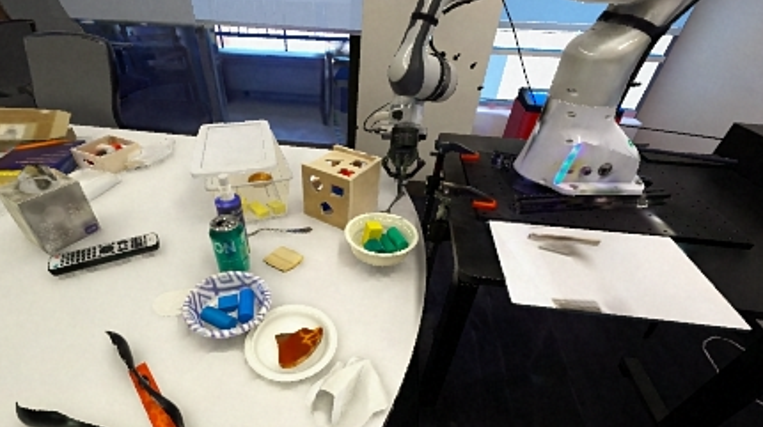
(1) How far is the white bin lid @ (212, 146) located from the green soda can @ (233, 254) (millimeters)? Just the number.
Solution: 414
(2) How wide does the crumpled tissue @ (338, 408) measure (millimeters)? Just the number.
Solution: 109
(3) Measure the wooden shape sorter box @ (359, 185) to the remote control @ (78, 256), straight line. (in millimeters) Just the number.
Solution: 608
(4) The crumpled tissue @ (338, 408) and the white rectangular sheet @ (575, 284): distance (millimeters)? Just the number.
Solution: 386
